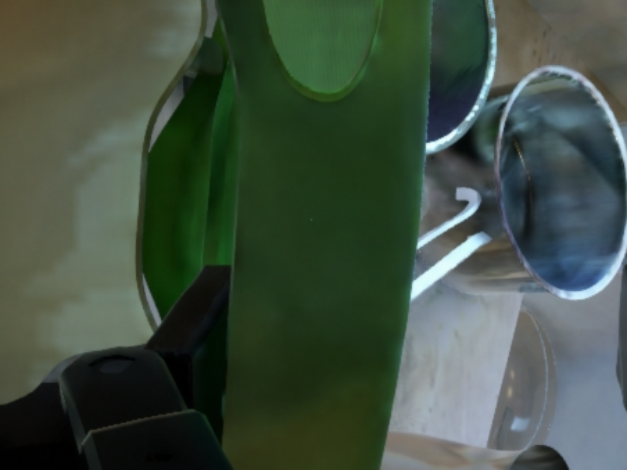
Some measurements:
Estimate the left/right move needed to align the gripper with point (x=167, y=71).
About 0.093 m left.
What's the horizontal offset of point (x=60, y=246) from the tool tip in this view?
From here, 0.136 m left.
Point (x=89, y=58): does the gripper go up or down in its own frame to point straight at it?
It's up in the gripper's frame.
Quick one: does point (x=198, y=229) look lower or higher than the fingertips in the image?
Point (x=198, y=229) is higher in the image.
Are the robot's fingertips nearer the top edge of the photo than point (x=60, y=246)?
No.
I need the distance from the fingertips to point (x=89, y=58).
roughly 0.260 m
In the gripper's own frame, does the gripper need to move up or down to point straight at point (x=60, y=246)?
Shift down.
